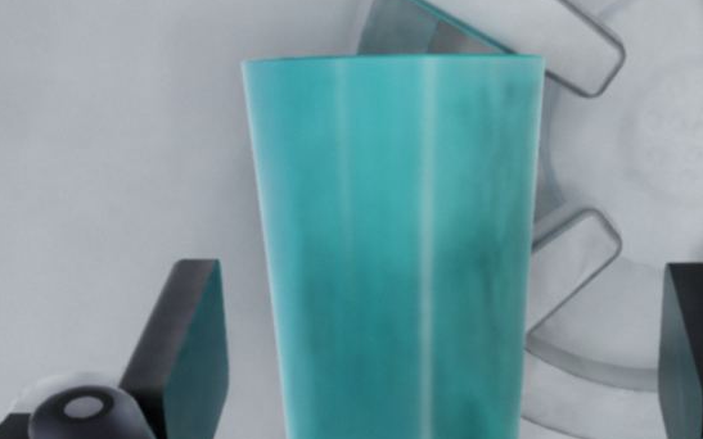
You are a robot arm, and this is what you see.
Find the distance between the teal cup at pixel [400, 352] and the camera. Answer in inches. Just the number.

8.7

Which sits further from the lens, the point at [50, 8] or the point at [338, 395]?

point at [50, 8]

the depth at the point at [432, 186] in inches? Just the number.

8.6

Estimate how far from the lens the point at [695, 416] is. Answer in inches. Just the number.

6.8

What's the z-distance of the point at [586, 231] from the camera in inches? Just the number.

10.3

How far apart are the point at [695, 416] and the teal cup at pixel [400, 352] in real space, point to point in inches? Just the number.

2.4

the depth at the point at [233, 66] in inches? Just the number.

10.8

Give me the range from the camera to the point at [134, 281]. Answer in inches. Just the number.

11.2

